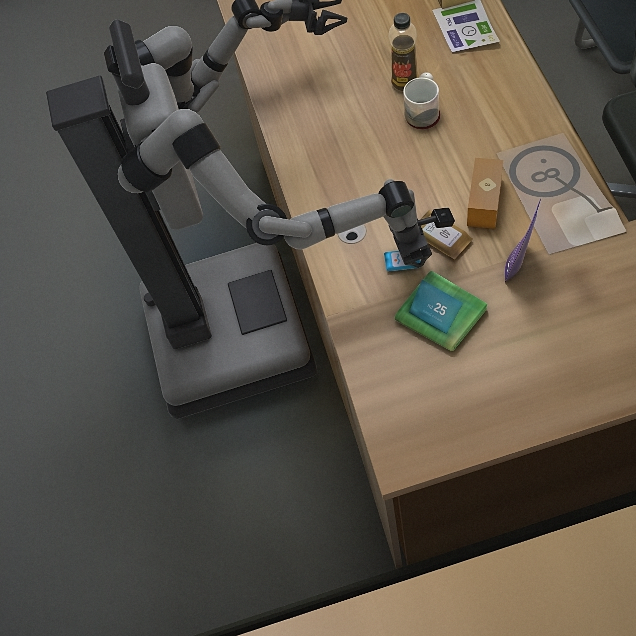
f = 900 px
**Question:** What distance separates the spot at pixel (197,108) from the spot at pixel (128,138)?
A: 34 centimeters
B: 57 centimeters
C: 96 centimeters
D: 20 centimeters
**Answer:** A

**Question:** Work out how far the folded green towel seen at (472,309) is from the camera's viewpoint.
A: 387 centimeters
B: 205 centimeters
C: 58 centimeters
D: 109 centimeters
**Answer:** B

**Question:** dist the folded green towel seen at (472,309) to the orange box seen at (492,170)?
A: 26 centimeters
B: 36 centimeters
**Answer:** B

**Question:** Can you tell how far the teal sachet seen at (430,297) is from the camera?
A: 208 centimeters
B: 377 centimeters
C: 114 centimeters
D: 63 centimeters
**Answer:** A

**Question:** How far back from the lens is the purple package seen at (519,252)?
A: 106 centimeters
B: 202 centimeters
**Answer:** B

